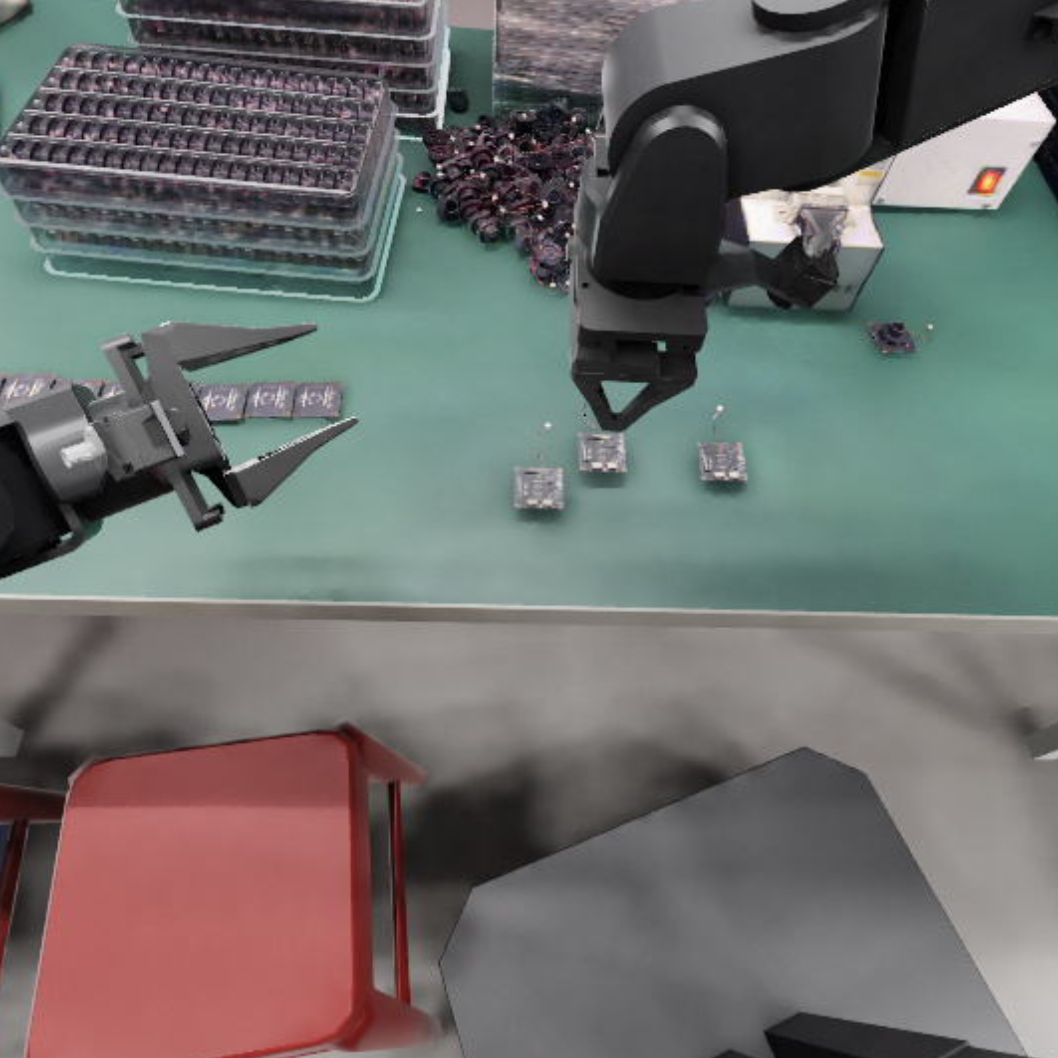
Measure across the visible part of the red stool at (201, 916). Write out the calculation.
Real size ≈ 39.4 cm
Edges: (41, 938), (404, 890)
Apparent size = √((404 - 41)² + (938 - 890)²) = 366 px
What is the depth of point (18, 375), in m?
0.608
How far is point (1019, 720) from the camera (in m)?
1.327
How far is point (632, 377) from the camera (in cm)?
38.6
